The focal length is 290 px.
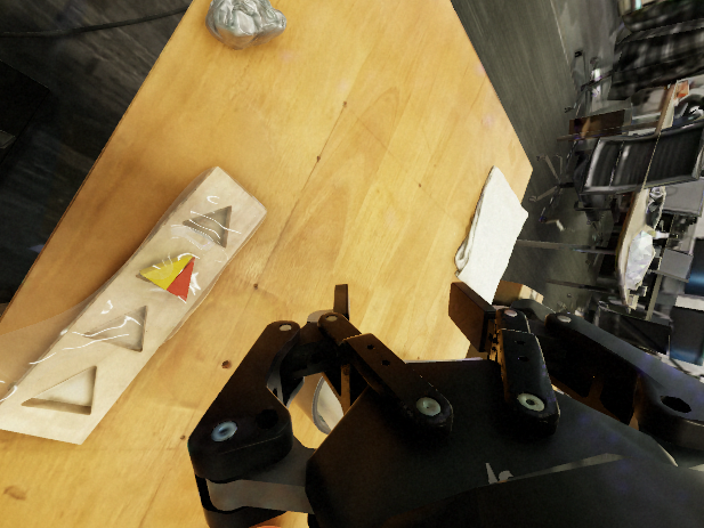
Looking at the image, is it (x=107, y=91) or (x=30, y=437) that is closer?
(x=30, y=437)

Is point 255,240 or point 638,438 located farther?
point 255,240

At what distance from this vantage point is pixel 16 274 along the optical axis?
2.414ft

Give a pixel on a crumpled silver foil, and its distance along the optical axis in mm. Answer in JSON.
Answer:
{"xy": [244, 29], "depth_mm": 207}

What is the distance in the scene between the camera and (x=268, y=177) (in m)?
0.268

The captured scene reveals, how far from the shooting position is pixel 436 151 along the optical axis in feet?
1.360

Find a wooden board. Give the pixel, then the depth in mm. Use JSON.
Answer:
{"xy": [159, 294], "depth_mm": 205}

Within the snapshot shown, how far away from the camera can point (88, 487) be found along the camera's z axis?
0.717 ft

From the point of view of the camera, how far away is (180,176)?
22.5 centimetres

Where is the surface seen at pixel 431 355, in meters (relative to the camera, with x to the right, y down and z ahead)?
(0.134, 0.152, 0.489)

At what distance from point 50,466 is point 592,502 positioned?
0.315 m

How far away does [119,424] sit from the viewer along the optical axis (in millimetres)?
225

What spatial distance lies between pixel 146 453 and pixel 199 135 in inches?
10.41

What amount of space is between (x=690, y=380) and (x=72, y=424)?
1.034 ft

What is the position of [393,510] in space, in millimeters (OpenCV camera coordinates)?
(8, 46, 55)

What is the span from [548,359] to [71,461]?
316mm

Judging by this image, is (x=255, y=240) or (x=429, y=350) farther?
(x=429, y=350)

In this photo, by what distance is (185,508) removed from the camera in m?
0.268

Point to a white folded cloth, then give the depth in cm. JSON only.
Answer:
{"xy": [476, 252], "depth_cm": 49.7}

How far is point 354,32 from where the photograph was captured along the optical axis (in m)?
0.301
